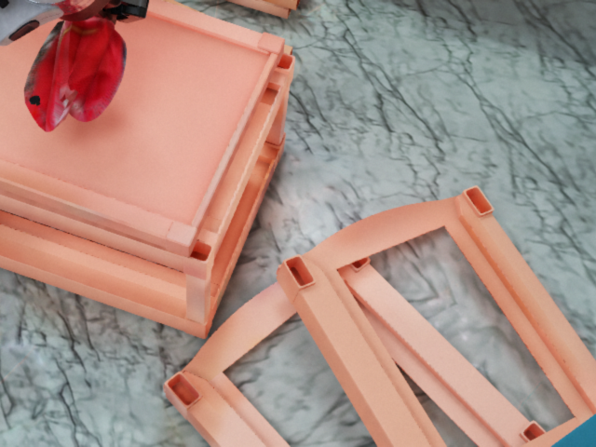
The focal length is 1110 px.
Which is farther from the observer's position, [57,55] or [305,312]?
[305,312]

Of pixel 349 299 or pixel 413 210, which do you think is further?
pixel 413 210

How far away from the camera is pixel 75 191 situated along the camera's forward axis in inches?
45.40

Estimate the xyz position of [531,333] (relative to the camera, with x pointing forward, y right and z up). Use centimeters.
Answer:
(132.5, 27.8, -13.2)

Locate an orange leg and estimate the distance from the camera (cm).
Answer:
[195, 304], 125.4 cm

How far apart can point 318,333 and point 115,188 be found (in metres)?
0.286

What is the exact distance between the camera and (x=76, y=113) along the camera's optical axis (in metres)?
1.125

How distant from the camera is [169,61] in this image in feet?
4.103

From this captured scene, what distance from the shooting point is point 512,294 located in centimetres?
134.5

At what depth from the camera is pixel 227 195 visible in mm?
1217

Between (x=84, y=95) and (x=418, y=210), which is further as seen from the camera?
(x=418, y=210)

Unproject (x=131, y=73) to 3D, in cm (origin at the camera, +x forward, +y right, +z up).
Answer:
(123.9, -18.6, 16.8)

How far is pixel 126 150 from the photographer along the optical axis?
3.903 ft

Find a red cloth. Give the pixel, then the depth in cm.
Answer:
(84,83), 112.1 cm

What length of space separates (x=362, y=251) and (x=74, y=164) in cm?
36.6

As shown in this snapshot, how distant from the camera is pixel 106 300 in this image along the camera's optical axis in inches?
52.29

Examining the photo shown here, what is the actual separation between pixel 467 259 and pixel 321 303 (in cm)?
21.0

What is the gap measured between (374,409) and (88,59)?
0.481 m

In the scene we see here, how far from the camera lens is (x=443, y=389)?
129.6 cm
